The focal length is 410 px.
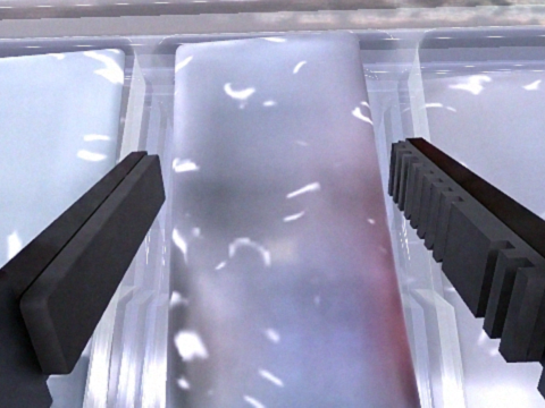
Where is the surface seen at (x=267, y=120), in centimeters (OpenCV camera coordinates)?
(-0.2, -2.4, 11.8)

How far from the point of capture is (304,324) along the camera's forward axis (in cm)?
9.9

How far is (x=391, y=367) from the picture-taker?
0.096 metres

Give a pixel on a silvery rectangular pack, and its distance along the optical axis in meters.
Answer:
[283, 137], 0.116 meters

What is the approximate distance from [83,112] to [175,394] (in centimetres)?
8.3

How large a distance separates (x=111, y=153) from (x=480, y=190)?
98mm

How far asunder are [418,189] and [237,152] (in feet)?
0.176

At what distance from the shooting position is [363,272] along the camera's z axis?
103mm

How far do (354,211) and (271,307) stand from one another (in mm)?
33

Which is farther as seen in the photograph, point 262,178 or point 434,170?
point 262,178

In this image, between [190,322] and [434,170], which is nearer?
[434,170]

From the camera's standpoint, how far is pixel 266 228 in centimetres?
10.7

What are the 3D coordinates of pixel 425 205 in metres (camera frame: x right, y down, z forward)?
(0.027, 0.000, 0.075)

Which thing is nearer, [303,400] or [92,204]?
[92,204]

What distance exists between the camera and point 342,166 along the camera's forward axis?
113 mm

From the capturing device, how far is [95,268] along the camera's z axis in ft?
0.190

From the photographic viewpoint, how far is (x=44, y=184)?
0.113 meters

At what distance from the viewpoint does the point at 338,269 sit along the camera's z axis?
0.103 metres
